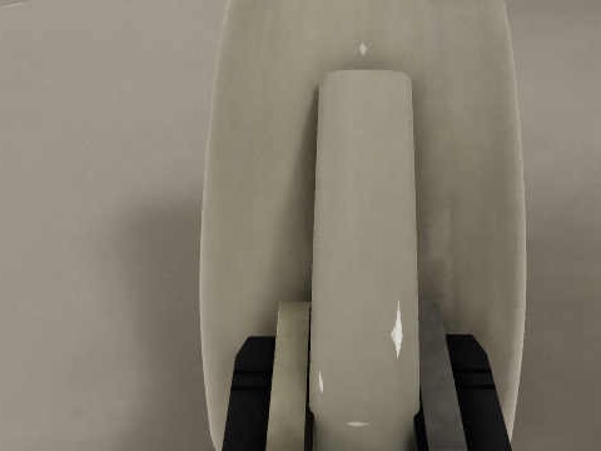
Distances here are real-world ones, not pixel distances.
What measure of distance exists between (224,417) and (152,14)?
50.4cm

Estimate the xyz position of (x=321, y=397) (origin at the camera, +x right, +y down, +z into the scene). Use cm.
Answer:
(0.3, 2.3, 11.1)

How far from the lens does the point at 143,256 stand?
319 millimetres

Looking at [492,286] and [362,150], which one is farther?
[492,286]

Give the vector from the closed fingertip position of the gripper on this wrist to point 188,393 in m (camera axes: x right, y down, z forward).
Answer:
(-0.044, 0.030, 0.108)

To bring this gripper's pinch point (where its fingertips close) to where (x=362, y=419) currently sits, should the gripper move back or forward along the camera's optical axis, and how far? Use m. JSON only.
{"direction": "back", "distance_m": 0.031}

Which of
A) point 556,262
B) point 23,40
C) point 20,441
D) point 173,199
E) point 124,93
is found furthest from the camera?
point 23,40

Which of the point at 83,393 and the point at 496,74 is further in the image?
the point at 83,393

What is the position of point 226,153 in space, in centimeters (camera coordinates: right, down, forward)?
(-1.3, -1.3, 14.5)

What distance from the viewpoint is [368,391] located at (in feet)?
0.362

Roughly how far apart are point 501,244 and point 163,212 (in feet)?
0.738

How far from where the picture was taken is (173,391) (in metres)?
0.251

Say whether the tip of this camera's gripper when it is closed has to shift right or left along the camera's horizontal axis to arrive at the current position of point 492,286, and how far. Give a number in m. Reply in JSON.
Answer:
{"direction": "right", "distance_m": 0.025}

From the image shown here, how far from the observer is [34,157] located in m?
0.399

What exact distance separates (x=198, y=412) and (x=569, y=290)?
14.3 centimetres

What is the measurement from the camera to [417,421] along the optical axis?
109 millimetres

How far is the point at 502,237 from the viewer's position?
14.6cm

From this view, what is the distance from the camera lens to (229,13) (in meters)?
0.141

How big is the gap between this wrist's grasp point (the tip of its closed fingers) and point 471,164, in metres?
0.037

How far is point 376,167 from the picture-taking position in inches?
4.65

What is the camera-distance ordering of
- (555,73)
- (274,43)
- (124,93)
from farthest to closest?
(555,73)
(124,93)
(274,43)

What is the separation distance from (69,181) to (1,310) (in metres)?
0.101

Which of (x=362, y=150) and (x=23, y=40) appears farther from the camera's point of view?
(x=23, y=40)

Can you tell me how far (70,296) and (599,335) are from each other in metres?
0.185

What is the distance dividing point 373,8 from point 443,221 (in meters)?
0.037

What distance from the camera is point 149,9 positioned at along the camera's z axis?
63.3 cm

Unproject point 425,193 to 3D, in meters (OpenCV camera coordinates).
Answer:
(0.020, -0.005, 0.133)
